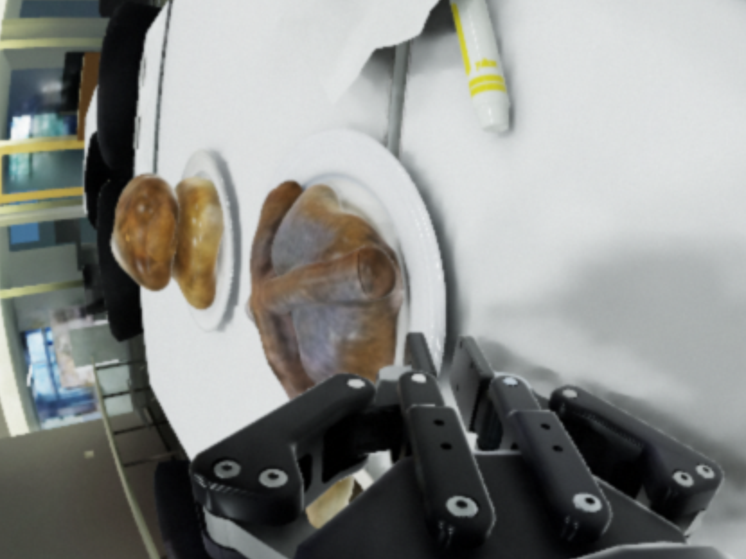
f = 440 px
Q1. Lateral offset direction of the white plate seen at <211, 322> relative to the TCP: left or right? Reply in plain English.
A1. Relative to my fingers, the white plate seen at <211, 322> is on my left.

Q2. Tell me how the hand must move, in its own frame, to be at the yellow striped pen. Reply in plain English.
A2. Measured from the fingertips in the gripper frame, the yellow striped pen lies 1.5 centimetres right, 12.8 centimetres up and 1.4 centimetres forward.

Q3. my fingertips and the brown bread seen at <329, 329>, less than 4 centimetres apart? (Y/N)
A3. N

Q4. Quick check: fingertips to the white plate seen at <211, 322>, along the approach axis, how far? Reply in plain English.
A4. The gripper's remaining advance to be level with the white plate seen at <211, 322> is 24.1 centimetres.

Q5. From the wrist cam's point of view, where is pixel <378, 78> relative to the gripper's aim, horizontally and vertically? Reply in plain English.
A5. The lateral and vertical move bringing the gripper in line with pixel <378, 78> is 2.1 centimetres left and 11.9 centimetres up.

Q6. gripper pushed 16 centimetres where it points... still short of pixel <378, 78>? (Y/N)
A6. N

